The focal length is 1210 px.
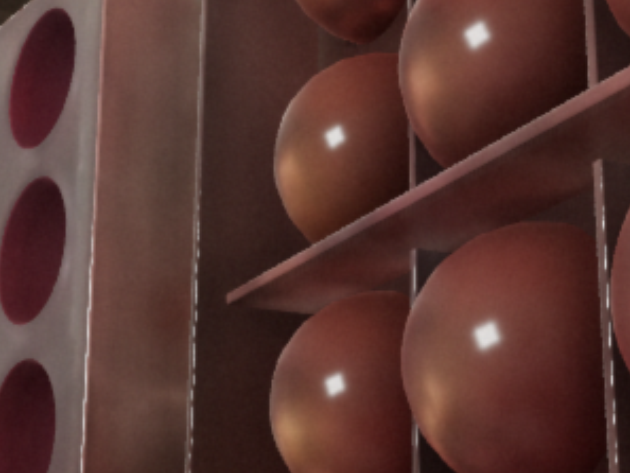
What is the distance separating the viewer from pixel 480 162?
133 mm

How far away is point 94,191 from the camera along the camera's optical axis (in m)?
0.23

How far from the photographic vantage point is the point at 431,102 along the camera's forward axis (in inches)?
5.84

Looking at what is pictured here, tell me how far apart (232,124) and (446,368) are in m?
0.09

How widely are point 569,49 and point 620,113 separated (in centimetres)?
2.4

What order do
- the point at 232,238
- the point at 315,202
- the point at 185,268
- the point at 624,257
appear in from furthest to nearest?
1. the point at 185,268
2. the point at 232,238
3. the point at 315,202
4. the point at 624,257

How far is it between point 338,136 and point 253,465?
0.184ft

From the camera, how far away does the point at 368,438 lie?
0.541 ft

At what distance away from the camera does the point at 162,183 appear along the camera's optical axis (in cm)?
24.4

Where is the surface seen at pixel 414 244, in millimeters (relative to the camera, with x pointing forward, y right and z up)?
(164, 14, -1)

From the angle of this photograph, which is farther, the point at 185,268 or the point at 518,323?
the point at 185,268

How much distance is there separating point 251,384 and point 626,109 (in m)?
0.10

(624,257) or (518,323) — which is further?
(518,323)

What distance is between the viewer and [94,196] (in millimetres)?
235

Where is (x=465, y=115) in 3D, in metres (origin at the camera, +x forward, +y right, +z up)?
(0.145, 0.018, 0.014)

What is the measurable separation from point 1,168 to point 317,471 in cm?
13.3

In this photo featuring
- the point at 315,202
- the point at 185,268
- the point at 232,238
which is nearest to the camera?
the point at 315,202

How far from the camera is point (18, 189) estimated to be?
264 millimetres

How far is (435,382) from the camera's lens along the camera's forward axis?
0.448 feet

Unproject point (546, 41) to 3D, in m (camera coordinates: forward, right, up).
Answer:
(0.140, 0.027, 0.023)

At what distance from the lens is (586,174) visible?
136 mm

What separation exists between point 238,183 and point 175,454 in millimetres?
57
